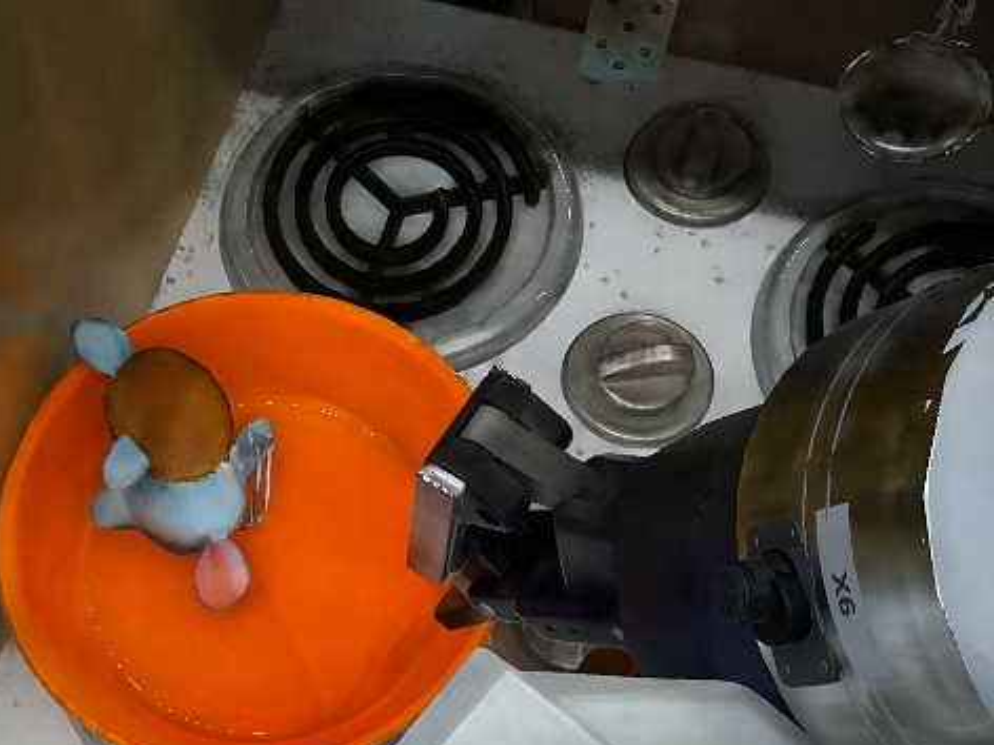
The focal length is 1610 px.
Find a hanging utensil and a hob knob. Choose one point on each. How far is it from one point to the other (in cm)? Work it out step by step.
Hanging utensil: pixel (933, 78), depth ≈ 52.5 cm
Hob knob: pixel (645, 384), depth ≈ 55.9 cm
Difference across the image ≈ 13.2 cm
Depth difference = 55.9 − 52.5 = 3.4 cm
Distance = √(difference across the image² + depth difference²) = √(13.2² + 3.4²) = 13.6 cm
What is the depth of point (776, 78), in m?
0.626
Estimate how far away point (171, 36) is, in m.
0.537
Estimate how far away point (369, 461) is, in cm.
54.0
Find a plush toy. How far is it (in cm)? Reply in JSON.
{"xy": [146, 474], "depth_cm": 51.9}
